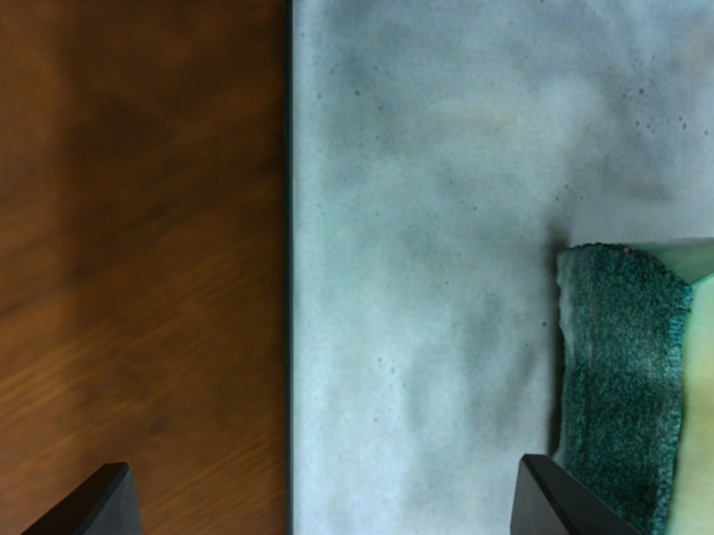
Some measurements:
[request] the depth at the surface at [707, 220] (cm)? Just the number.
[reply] 22.3
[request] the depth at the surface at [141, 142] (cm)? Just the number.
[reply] 18.8
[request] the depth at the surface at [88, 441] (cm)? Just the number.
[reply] 19.1
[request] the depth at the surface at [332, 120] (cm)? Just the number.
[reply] 19.2
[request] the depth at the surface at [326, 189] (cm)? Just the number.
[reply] 19.3
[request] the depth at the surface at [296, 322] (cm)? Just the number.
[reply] 19.2
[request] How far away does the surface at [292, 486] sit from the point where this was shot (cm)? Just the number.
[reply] 15.9
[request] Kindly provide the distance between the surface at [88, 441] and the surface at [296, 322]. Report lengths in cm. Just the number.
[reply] 6.1
